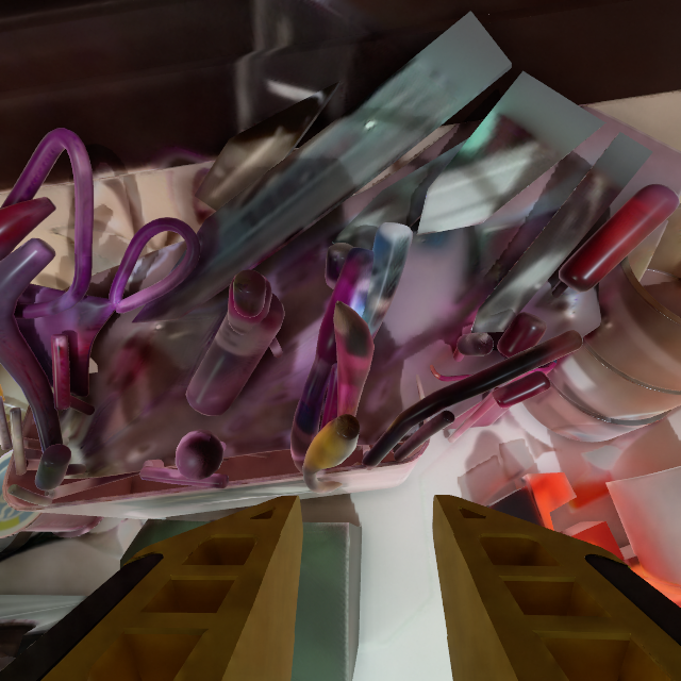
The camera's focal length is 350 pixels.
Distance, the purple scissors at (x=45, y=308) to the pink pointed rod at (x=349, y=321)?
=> about 14.6 cm
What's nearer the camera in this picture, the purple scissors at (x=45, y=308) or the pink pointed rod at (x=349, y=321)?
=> the pink pointed rod
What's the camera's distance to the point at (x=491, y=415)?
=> about 23.0 cm
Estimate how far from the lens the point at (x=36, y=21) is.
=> about 12.7 cm
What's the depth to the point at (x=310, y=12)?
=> about 13.2 cm
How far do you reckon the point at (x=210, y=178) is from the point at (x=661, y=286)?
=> about 26.7 cm
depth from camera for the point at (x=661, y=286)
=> about 21.2 cm
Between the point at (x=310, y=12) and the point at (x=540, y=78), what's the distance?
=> about 10.5 cm
